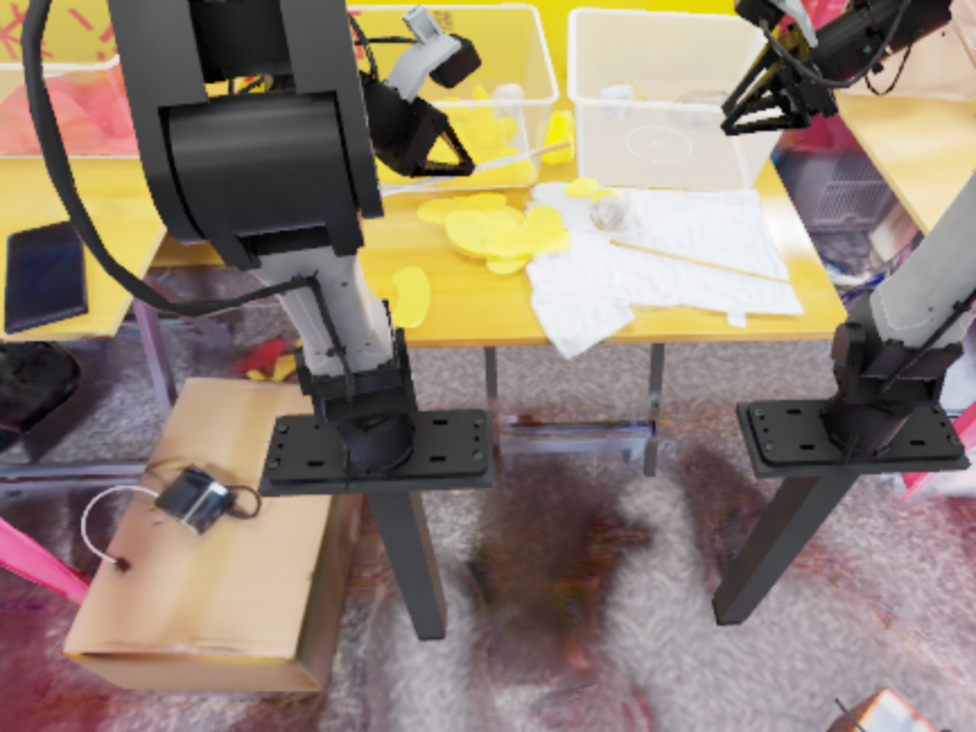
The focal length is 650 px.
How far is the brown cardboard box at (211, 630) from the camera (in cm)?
90.8
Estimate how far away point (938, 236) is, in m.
0.475
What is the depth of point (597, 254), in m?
0.839
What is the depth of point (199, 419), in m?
1.027
